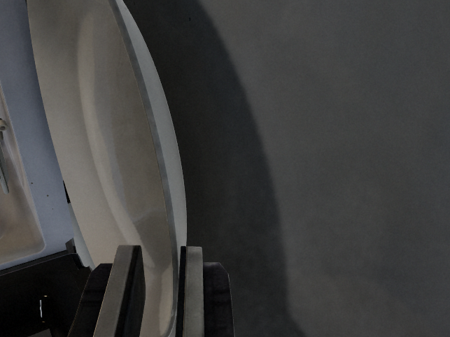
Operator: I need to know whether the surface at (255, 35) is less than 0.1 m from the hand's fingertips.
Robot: yes
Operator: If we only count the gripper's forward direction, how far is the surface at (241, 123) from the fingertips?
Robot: 0.3 in
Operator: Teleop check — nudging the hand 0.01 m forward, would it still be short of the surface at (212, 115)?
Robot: yes
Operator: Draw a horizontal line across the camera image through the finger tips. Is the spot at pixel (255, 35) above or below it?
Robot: above
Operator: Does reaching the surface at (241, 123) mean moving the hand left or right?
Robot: right
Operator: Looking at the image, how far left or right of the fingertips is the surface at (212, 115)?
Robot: right by 0.6 in
